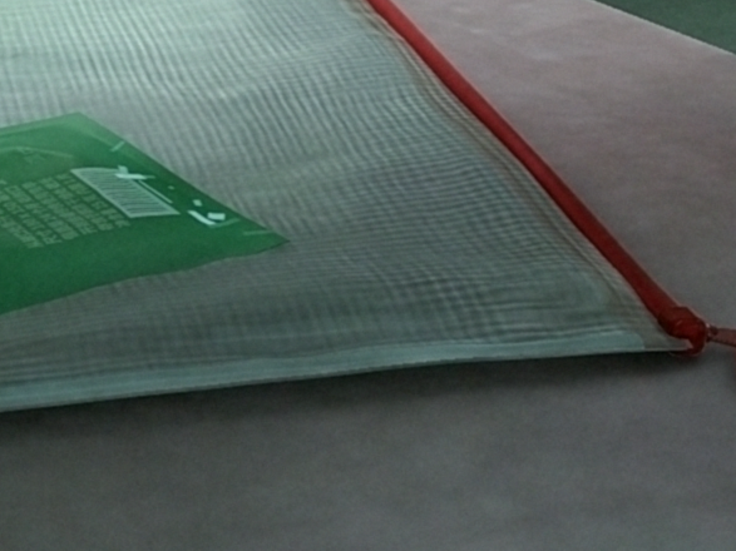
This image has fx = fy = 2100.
how far away is the spot at [423, 143] from the camera in this shot
In camera coordinates, the spot at [423, 143] has a depth of 49.9 cm.
How long would a straight line from the spot at [544, 345] to the spot at [245, 372] be?
Measured point to point, the spot at [544, 345] and the spot at [245, 372] are 5.8 cm apart.
how far away is the spot at [124, 213] from the camera in this shot
The spot at [124, 213] lies at roughly 44.8 cm from the camera.
Need the closer of the spot at [428, 297] and the spot at [337, 178] to the camera.
In the comparison between the spot at [428, 297] and the spot at [337, 178], the closer to the camera is the spot at [428, 297].
What is the distance between the camera and the spot at [245, 372]?
Looking through the camera, the spot at [245, 372] is about 38.5 cm away.
The spot at [428, 297] to the spot at [64, 293], how far?
A straight line from the spot at [428, 297] to the spot at [64, 293] would be 7.3 cm long.
